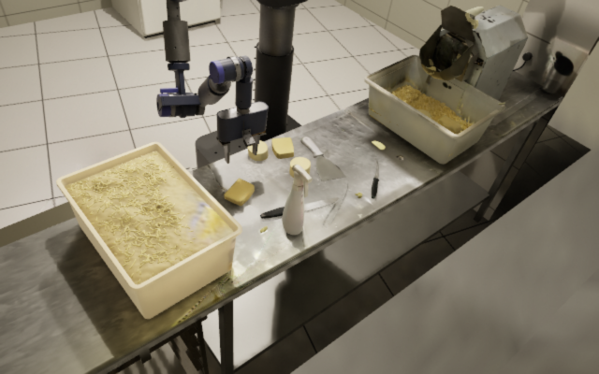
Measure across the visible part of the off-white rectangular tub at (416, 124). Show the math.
Physical size ≈ 46.9 cm
Edge pixels: (380, 70), (480, 138)
Size in the image = √((480 - 380)² + (138 - 70)²) = 121 px
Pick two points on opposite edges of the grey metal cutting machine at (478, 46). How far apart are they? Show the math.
Physical size ≈ 31.8 cm
Edge pixels: (466, 82), (491, 8)
Size in the image = √((491 - 466)² + (82 - 8)²) = 78 px
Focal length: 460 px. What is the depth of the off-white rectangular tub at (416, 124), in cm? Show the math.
Depth = focal length × physical size / size in the image = 460 × 46.9 / 121 = 178.3 cm
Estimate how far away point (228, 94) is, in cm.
333.8
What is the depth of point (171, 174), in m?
1.27
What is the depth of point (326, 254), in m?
2.11
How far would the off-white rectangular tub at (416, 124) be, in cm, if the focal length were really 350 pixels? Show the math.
Depth = focal length × physical size / size in the image = 350 × 46.9 / 121 = 135.7 cm
